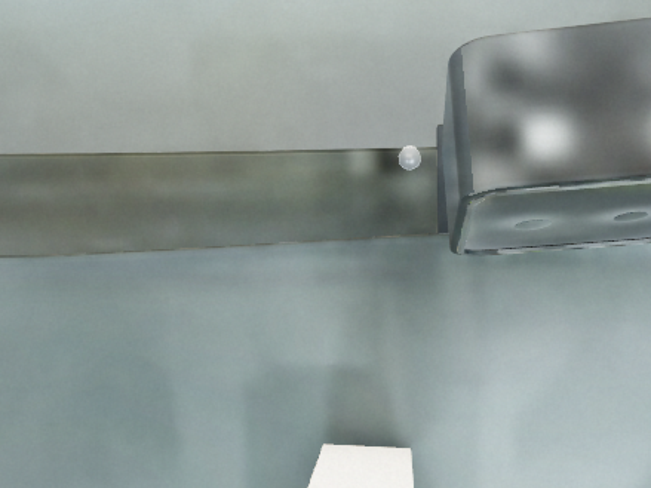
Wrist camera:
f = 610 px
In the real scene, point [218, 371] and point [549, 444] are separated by 82mm, point to point.
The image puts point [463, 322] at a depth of 144mm.
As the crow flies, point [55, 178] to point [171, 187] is 30mm.
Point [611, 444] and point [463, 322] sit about 45mm from each other.
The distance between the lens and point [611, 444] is 140mm.
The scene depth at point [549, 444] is 142mm.
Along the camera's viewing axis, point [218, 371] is 151mm out.
